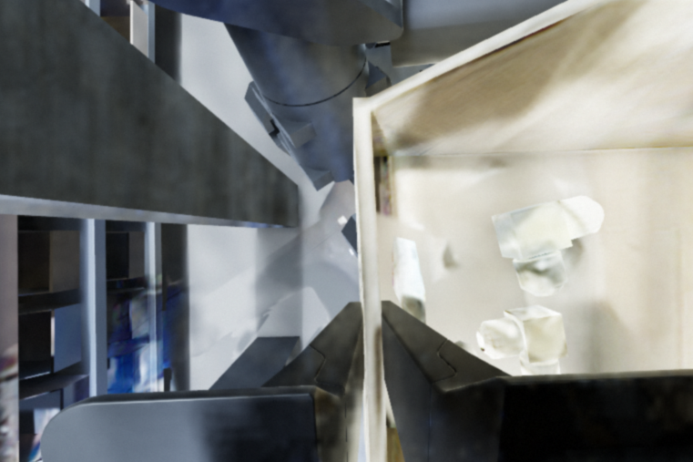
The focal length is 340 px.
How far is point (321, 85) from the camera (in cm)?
14.5
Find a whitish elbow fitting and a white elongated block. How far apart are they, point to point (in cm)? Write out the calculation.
Whitish elbow fitting: at (532, 243), depth ≈ 13.4 cm
White elongated block: at (404, 288), depth ≈ 14.7 cm
Difference across the image ≈ 5.3 cm
Depth difference = 14.7 − 13.4 = 1.3 cm
Distance = √(difference across the image² + depth difference²) = √(5.3² + 1.3²) = 5.5 cm
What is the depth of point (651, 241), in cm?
15.4
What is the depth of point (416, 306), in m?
0.145
